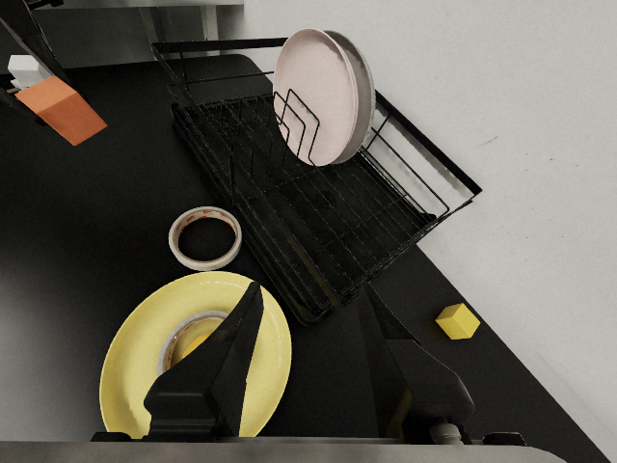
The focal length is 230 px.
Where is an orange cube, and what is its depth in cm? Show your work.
Position in the image: (74, 116)
Endpoints: (49, 124), (77, 91)
Span in the image = sqrt((77 - 49)^2 + (124 - 91)^2) = 43 px
Real span: about 3.6 cm
Depth = focal length * real span / span in the image = 230 * 3.6 / 43 = 19.3 cm
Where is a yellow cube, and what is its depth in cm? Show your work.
Position in the image: (453, 323)
Endpoints: (446, 333), (469, 310)
Span in the image = sqrt((469 - 446)^2 + (333 - 310)^2) = 33 px
Real span: about 4.8 cm
Depth = focal length * real span / span in the image = 230 * 4.8 / 33 = 33.5 cm
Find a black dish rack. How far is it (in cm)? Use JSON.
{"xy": [274, 41], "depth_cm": 38.6}
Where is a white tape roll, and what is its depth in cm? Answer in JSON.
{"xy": [166, 358], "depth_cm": 23.5}
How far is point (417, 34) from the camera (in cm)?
33.2
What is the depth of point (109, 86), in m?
0.412
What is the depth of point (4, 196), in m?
0.288
